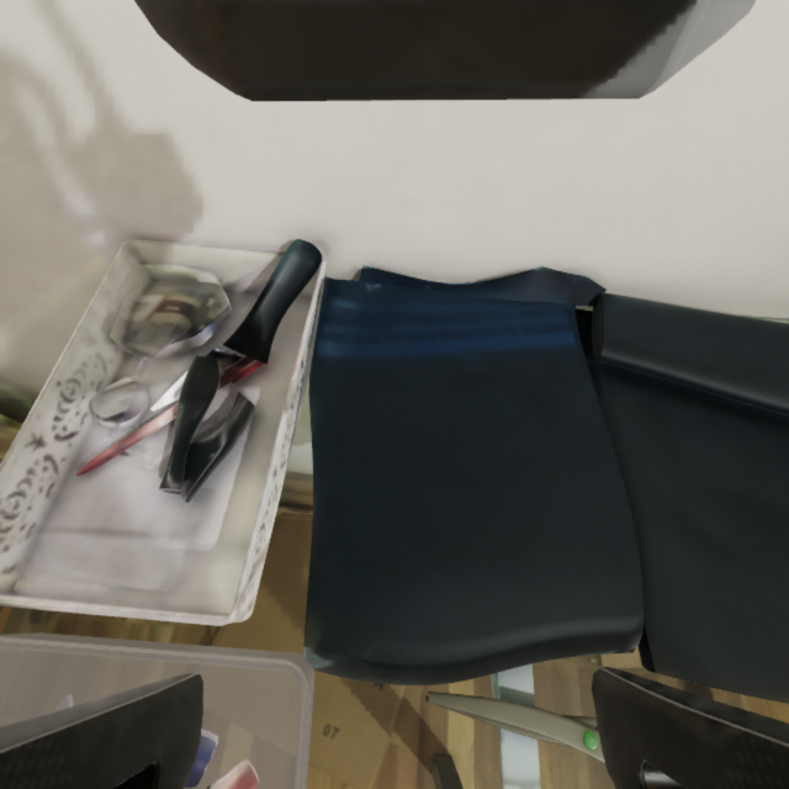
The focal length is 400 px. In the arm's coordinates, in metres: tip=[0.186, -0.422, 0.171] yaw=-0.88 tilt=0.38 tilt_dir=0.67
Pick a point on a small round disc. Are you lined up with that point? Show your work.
Small round disc: at (127, 395)
Spot straight below the gripper: (393, 625)
Error right in the picture ≈ -0.201 m
Error up in the picture ≈ 0.148 m
Picture right, in the arm's axes = (cos(yaw), sin(yaw)) = (cos(-0.88), sin(-0.88)) = (0.637, -0.771)
Picture up, in the arm's axes = (-sin(yaw), cos(yaw)) = (0.771, 0.637)
Move = error right × picture right + error up × picture up = -0.201 × (0.637, -0.771) + 0.148 × (0.771, 0.637) = (-0.014, 0.249) m
Target = tip + move = (0.186, -0.422) + (-0.014, 0.249) = (0.172, -0.173) m
Distance to move = √((-0.014)² + 0.249²) = 0.249 m
Lined up (within 0.02 m)? 0.249 ≥ 0.02, so no
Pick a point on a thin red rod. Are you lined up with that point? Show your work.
Thin red rod: at (102, 456)
Spot straight below the gripper: (393, 625)
Error right in the picture ≈ -0.204 m
Error up in the picture ≈ 0.100 m
Picture right, in the arm's axes = (cos(yaw), sin(yaw)) = (cos(-0.88), sin(-0.88)) = (0.637, -0.771)
Picture up, in the arm's axes = (-sin(yaw), cos(yaw)) = (0.771, 0.637)
Move = error right × picture right + error up × picture up = -0.204 × (0.637, -0.771) + 0.100 × (0.771, 0.637) = (-0.053, 0.221) m
Target = tip + move = (0.186, -0.422) + (-0.053, 0.221) = (0.133, -0.201) m
Distance to move = √((-0.053)² + 0.221²) = 0.227 m
Lined up (within 0.02 m)? 0.227 ≥ 0.02, so no
